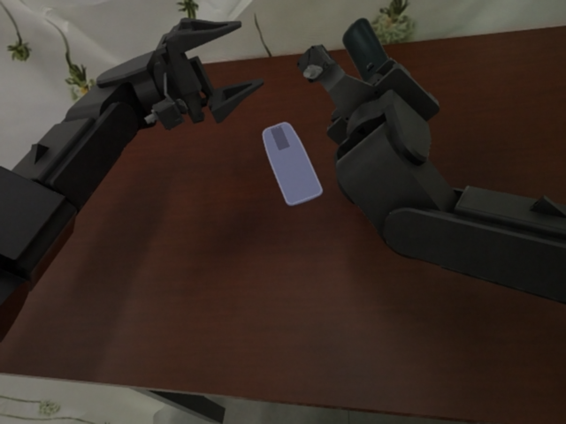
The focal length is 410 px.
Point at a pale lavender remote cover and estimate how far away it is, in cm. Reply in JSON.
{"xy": [283, 143], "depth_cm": 63.6}
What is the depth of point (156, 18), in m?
0.72
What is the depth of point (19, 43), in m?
0.64
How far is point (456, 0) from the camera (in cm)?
65.3
